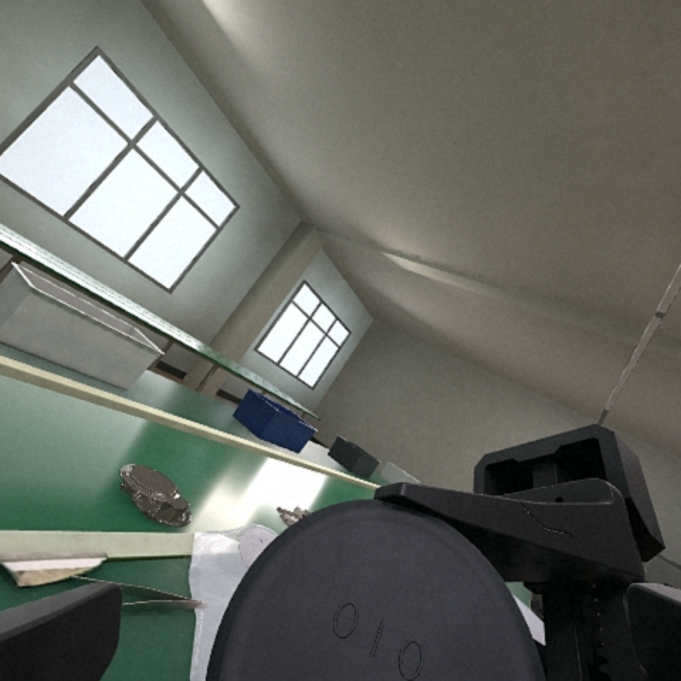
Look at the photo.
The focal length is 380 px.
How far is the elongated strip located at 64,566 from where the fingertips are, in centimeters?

The elongated strip located at 64,566 is 39.2 cm away.

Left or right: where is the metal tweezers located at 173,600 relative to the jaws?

That's left.

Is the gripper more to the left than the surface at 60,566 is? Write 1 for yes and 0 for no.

0

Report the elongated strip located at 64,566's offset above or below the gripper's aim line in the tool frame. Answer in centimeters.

It's 11.0 cm down in the gripper's frame.

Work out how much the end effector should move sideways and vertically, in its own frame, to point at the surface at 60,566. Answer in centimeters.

Move 25.4 cm left and 10.9 cm down.

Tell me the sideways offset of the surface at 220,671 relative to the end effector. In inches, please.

It comes to 1.1 in left.

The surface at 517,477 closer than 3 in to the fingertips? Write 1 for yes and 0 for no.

0

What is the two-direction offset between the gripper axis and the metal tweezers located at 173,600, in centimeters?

Move 18.1 cm left and 16.3 cm down.

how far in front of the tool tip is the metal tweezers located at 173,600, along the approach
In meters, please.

Estimated 0.329 m.

